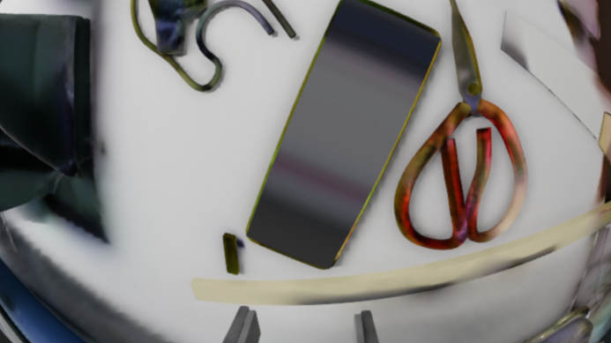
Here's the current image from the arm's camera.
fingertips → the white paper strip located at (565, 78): 23.8 centimetres
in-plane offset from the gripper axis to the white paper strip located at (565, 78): right: 19.3 centimetres, up: 11.9 centimetres
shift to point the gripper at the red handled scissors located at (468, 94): right: 9.9 centimetres, up: 10.1 centimetres
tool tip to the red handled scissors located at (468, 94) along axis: 7.3 centimetres
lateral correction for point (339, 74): right
